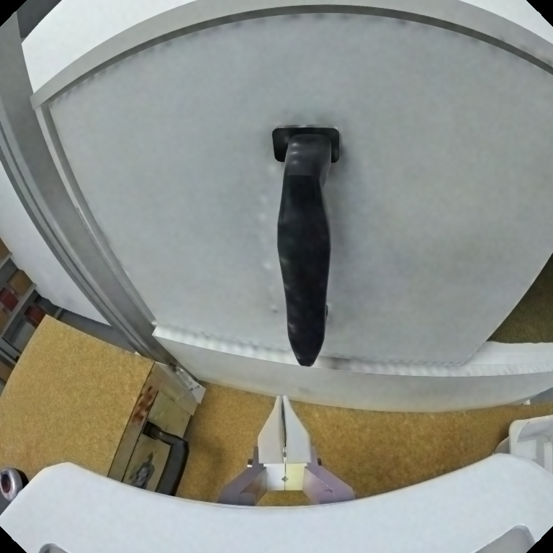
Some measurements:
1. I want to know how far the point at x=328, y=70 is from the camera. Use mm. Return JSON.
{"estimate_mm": 110}
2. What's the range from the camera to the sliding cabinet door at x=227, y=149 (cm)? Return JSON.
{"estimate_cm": 16.2}
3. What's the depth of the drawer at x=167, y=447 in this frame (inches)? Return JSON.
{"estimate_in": 15.9}
